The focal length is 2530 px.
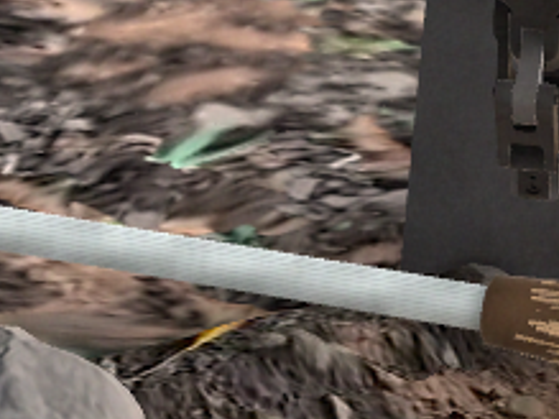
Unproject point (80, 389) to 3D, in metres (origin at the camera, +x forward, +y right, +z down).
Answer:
(1.199, -0.094, 0.085)

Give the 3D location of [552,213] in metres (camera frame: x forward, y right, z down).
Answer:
(1.464, 0.158, 0.002)

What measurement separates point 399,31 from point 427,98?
0.469 meters

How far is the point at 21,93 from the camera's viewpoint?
5.719 feet

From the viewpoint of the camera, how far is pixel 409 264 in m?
1.514

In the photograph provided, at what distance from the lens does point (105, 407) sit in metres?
1.197

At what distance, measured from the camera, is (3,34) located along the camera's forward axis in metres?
1.830

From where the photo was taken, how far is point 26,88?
1752 mm

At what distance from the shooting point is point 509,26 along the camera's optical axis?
1043 mm

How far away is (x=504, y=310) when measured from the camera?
1.379 meters

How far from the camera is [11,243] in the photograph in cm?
143.5

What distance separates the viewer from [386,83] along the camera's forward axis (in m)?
1.803

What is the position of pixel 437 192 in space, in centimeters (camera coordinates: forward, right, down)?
(147.3, 9.2, -1.0)
